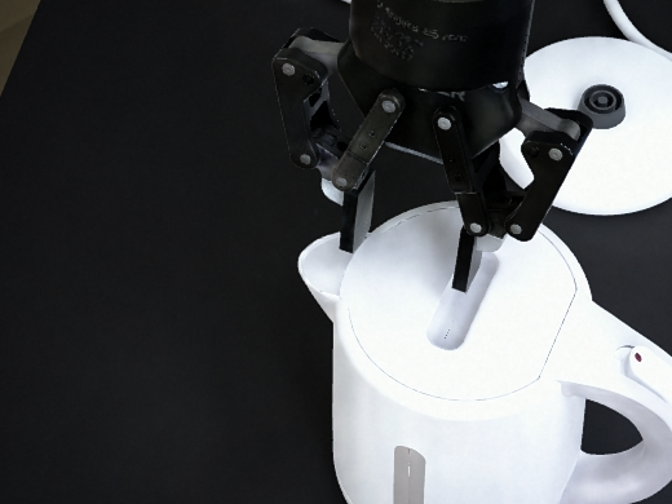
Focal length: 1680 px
Q1. Is the camera closer to the point at x=494, y=345 than to the point at x=49, y=166? Return a boolean.
A1. True

Q2. Depth estimate for the extension cord cable near x=632, y=38, please. Write numbers in words.
A2. One hundred eight centimetres

Q3. From the camera's point of view, is the point at x=651, y=312 more than 200 centimetres away? Return a boolean.
A3. False

Q4. So how far is the extension cord cable near x=632, y=38 from the point at x=451, y=12? Write numbers in words.
A4. Forty-five centimetres

